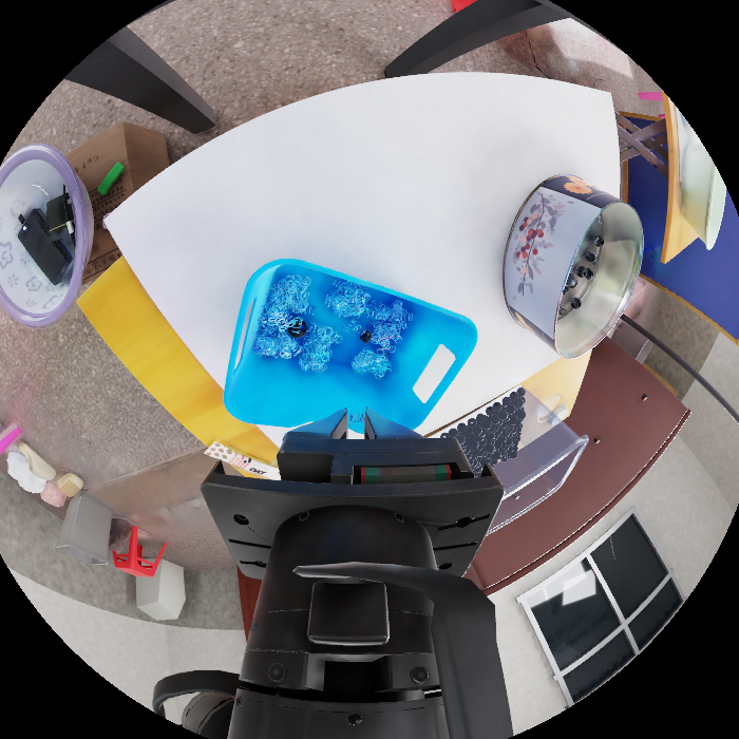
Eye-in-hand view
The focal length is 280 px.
By my estimate, the black electronic gadget at column 61, row 258 is 24.6 cm from the camera.
Seen from the camera, of the grey bin at column 90, row 512 and the metal tin at column 556, row 225 the further one is the grey bin.
Looking at the point at column 428, row 469 and the point at column 145, row 433, the one further back is the point at column 145, row 433.
